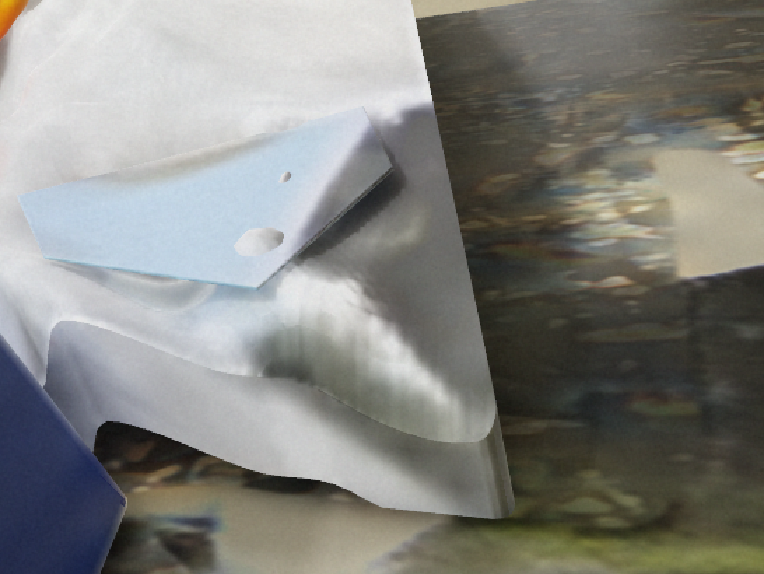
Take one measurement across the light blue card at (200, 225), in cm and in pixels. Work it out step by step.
True span ~ 6.7 cm
Edge pixels: (63, 261), (384, 179)
Apparent span = sqrt((384 - 63)**2 + (261 - 179)**2) = 331 px
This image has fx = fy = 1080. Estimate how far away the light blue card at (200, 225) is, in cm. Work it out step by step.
Distance = focal length * true span / apparent span = 1080 * 6.7 / 331 = 21.9 cm
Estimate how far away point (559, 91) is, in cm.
36.4
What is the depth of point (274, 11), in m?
0.289
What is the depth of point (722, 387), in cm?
22.2
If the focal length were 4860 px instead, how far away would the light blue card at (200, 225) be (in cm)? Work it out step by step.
Distance = focal length * true span / apparent span = 4860 * 6.7 / 331 = 98.4 cm
